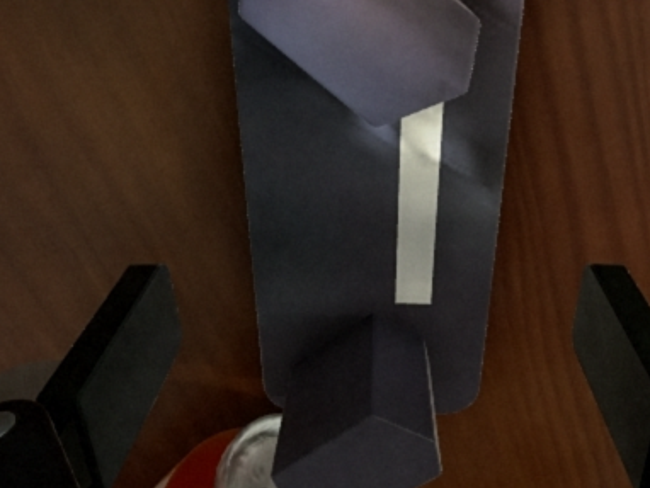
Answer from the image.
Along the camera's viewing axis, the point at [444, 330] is 0.16 meters out.
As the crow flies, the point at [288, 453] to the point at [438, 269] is 0.05 meters.
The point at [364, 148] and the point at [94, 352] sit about 0.07 meters from each other.
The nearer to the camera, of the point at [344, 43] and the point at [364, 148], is the point at [344, 43].
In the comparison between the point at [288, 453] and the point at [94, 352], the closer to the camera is the point at [94, 352].
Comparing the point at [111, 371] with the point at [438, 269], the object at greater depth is the point at [438, 269].
